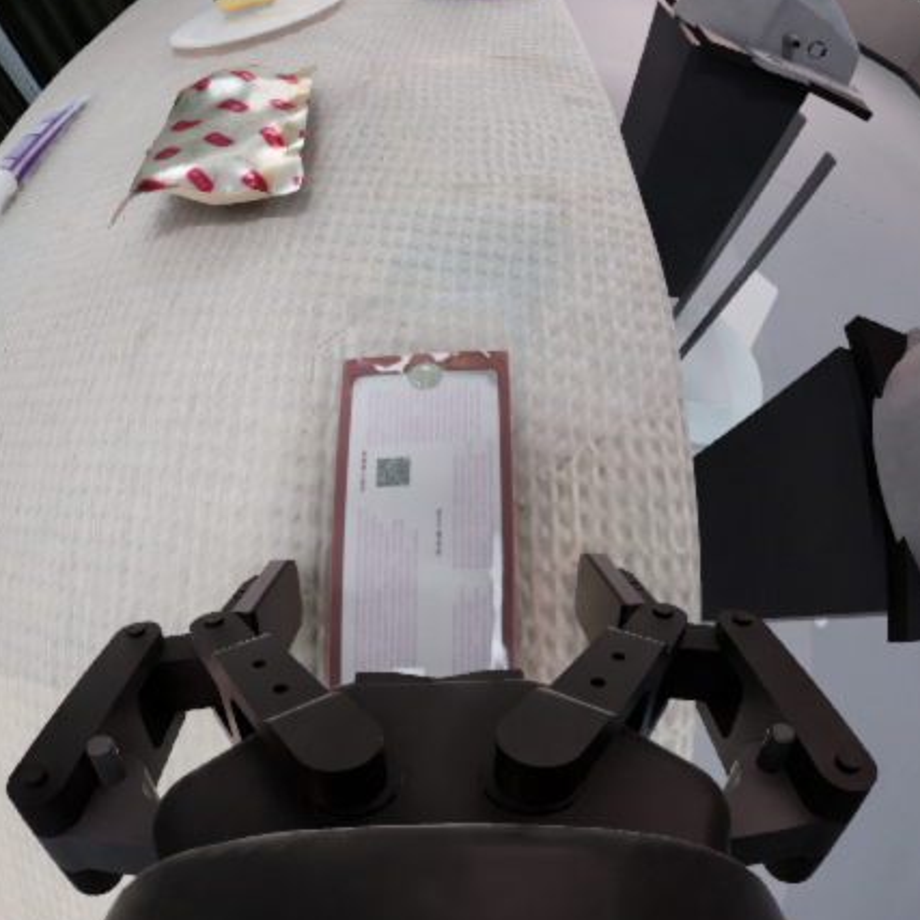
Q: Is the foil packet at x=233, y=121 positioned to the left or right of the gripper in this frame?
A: Left for the foil packet at x=233, y=121.
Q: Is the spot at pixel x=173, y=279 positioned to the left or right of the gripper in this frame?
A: Left for the spot at pixel x=173, y=279.
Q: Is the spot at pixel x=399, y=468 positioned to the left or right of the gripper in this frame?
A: Left for the spot at pixel x=399, y=468.
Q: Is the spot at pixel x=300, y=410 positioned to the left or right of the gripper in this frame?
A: Left for the spot at pixel x=300, y=410.
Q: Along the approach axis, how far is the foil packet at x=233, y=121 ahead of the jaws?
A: The foil packet at x=233, y=121: 10.1 centimetres.
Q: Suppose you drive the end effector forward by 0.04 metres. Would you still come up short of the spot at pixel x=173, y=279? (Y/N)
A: Y
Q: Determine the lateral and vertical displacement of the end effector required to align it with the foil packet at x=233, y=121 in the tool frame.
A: Shift 10.6 centimetres left and 20.8 centimetres up.
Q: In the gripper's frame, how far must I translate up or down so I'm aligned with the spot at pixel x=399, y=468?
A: Move 3.2 centimetres up.
